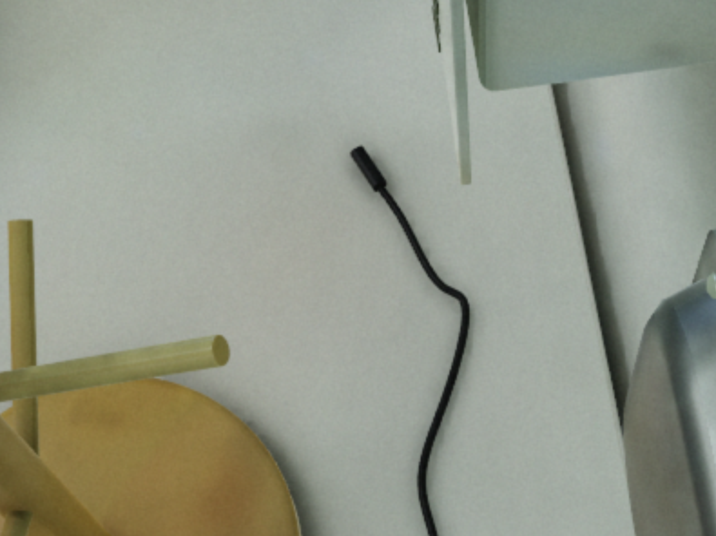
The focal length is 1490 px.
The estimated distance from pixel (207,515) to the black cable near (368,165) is 17.9cm.
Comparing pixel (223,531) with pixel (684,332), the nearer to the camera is pixel (684,332).
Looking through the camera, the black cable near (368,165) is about 69.2cm away.
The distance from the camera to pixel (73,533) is 54.7cm.
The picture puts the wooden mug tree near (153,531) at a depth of 61.7cm.
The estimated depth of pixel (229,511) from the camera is 61.8cm.
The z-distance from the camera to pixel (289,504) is 61.9cm.
